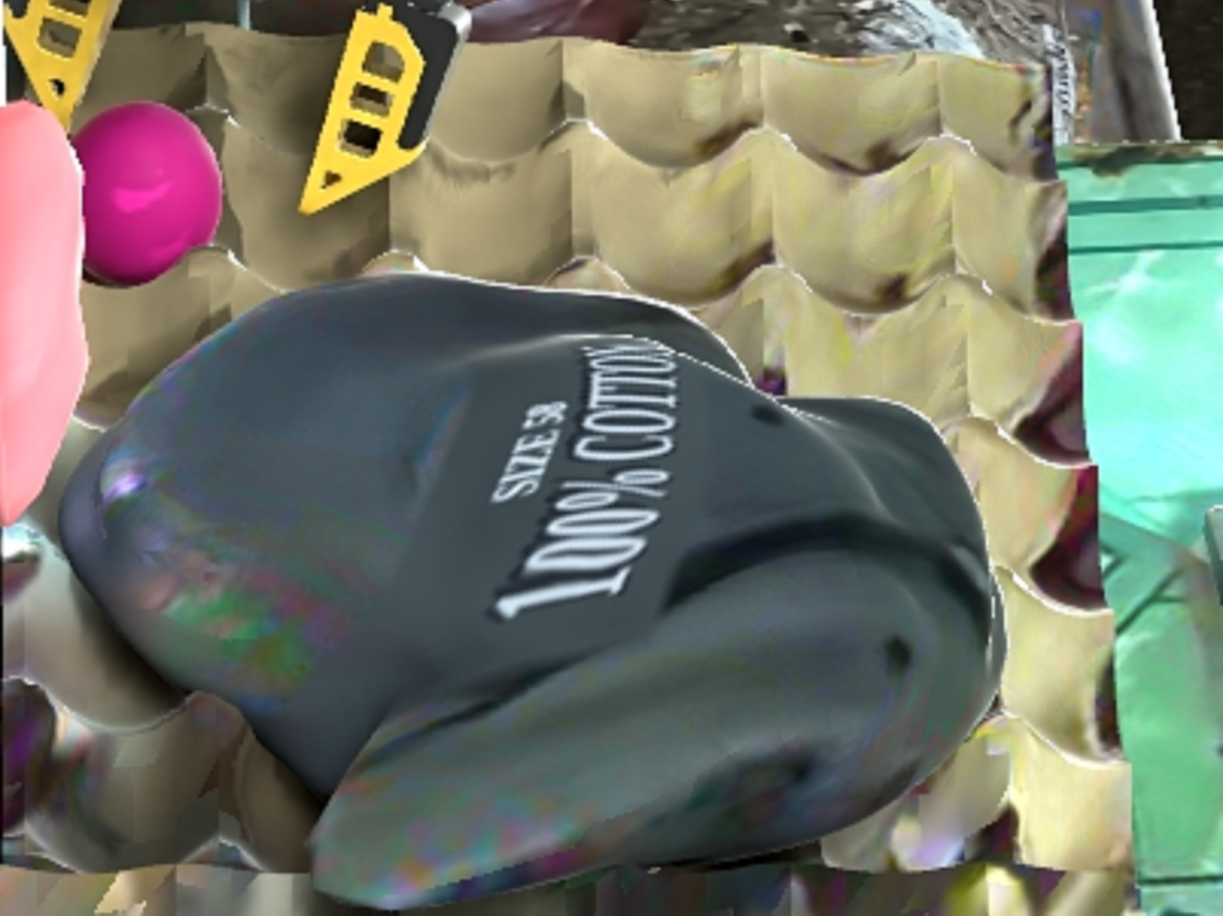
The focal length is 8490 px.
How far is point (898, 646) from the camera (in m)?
2.065
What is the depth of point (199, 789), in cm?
209.3
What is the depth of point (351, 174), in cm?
219.3
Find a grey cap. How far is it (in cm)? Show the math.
Pixel: (643, 634)
Edges: (122, 633), (976, 501)
Size in pixels = √((976 - 122)² + (633 - 501)²) = 864 px
Real size ≈ 21.6 cm
Distance = focal length × real size / size in pixels = 8490 × 21.6 / 864 = 212.2 cm
